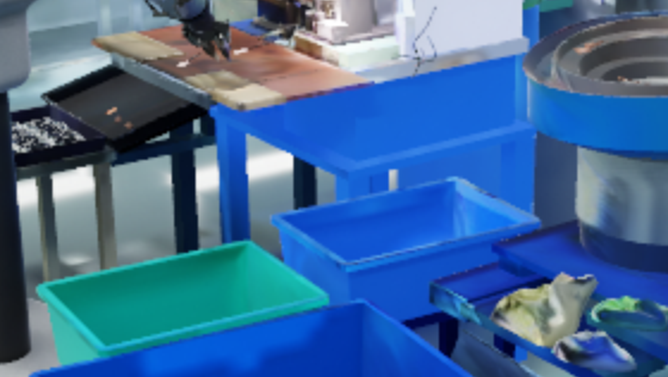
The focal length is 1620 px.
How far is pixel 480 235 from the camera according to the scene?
3.001m

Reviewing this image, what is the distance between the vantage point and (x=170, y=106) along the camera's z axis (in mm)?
3818

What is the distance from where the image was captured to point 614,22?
2.959 m

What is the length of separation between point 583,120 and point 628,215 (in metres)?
0.211

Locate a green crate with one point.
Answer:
[94,328]

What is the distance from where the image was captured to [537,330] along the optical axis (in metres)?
2.632

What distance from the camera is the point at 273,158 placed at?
16.740 ft

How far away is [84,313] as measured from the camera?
2.843 m

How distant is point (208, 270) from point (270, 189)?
1894mm

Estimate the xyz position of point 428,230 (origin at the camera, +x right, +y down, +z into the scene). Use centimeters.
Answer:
(19.2, 8.5, 328.7)

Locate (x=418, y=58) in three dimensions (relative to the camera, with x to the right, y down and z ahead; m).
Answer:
(0.169, -0.260, 3.229)

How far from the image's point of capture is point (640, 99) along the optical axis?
8.446 ft

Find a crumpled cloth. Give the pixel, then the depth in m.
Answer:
[631, 316], 2.566 m

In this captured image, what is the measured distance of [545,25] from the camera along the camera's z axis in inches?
166.06

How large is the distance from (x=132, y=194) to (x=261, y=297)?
1937 millimetres
